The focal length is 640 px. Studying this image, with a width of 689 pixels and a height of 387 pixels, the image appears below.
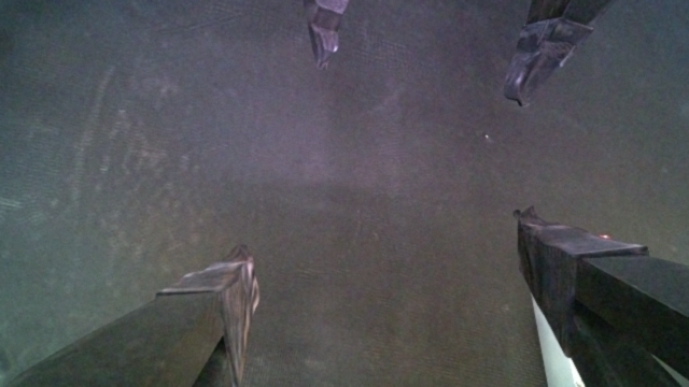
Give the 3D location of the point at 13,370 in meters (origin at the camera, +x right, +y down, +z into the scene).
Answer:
(-0.128, 0.068, 0.246)

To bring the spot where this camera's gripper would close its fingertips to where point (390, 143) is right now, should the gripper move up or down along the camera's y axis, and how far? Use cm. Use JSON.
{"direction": "up", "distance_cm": 3.9}

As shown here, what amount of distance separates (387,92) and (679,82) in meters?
0.229

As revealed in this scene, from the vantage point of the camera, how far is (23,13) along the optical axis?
313 mm

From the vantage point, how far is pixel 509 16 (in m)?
0.423

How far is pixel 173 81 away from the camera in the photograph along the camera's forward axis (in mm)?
323

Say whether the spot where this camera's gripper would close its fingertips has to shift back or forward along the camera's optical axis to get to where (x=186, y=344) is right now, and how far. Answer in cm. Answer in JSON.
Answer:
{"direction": "back", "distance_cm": 5.1}

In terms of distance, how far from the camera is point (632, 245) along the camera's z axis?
120 mm

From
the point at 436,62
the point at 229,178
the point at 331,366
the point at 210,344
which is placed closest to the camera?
the point at 210,344

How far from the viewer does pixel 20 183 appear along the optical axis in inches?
10.92

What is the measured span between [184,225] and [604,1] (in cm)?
19.5

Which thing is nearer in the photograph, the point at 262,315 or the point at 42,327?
the point at 42,327

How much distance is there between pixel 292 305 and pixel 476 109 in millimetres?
168

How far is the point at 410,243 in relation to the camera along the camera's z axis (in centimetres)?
32.4

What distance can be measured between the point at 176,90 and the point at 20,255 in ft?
0.354

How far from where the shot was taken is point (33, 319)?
255 millimetres

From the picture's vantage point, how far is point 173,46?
33.2 centimetres

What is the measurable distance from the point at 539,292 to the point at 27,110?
0.250 metres

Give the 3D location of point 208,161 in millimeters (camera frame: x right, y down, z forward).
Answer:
(-66, -15, 309)

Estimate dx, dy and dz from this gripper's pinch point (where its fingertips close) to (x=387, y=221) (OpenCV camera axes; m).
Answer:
(0.012, 0.003, 0.173)

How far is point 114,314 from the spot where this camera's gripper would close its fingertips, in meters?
0.160

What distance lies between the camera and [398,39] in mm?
383

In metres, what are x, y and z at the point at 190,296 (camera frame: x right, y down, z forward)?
(-0.029, 0.019, 0.119)

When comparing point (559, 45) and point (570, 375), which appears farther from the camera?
point (570, 375)

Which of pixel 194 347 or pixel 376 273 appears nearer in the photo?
pixel 194 347

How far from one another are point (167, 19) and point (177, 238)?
0.124 meters

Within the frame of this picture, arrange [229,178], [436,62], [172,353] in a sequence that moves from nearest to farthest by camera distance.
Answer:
[172,353]
[229,178]
[436,62]
